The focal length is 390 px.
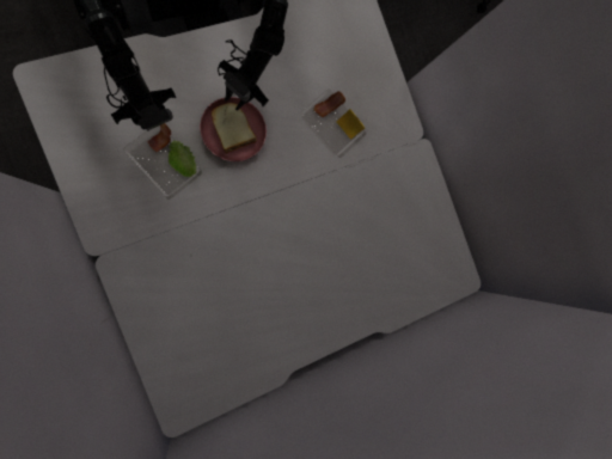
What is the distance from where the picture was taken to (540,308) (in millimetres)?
1149

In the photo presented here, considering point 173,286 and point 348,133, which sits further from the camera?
point 348,133

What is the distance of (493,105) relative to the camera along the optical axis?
3.597 ft

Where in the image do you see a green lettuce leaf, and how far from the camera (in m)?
[177, 153], 1.195 m

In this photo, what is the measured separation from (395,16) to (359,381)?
204.2 cm

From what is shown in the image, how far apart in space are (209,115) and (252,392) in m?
0.899

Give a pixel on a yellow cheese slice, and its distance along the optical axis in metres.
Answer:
(355,127), 1.325 metres

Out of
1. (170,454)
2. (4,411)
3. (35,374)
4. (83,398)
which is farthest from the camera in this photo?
(170,454)

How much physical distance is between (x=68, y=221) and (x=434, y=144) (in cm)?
122.0

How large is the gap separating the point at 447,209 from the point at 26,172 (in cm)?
184.7

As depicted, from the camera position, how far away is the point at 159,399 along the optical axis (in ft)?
3.884

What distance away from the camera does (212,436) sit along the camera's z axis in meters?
1.131

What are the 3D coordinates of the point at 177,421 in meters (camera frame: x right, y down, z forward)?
(-0.395, 0.590, 1.193)

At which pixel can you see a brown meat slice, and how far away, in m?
[154,141], 1.201 m

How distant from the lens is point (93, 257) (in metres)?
1.213

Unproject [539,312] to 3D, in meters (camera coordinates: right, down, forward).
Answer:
(0.680, 0.242, 1.130)

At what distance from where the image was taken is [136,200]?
1189 millimetres

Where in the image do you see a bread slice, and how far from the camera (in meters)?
[225,127], 1.216 meters

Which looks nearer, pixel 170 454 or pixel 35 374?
pixel 35 374

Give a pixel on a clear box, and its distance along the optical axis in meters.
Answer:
(175,182), 1.213 meters

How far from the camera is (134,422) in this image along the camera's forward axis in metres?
1.009

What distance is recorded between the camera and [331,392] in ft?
3.687

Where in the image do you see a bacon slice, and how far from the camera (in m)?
[331, 103], 1.323 m
